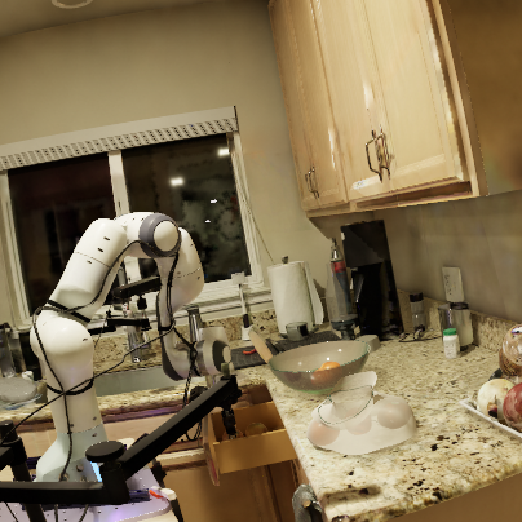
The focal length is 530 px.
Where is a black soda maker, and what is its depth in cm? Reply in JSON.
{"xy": [384, 300], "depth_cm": 181.2}
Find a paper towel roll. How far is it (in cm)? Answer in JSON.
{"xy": [291, 288], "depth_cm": 210.7}
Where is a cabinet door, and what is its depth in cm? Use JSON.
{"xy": [419, 107], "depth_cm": 100.6}
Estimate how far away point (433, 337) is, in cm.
171.1
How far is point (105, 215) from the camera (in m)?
2.213
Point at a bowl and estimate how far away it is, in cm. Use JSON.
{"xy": [297, 374], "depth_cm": 128.4}
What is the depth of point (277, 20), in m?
2.206
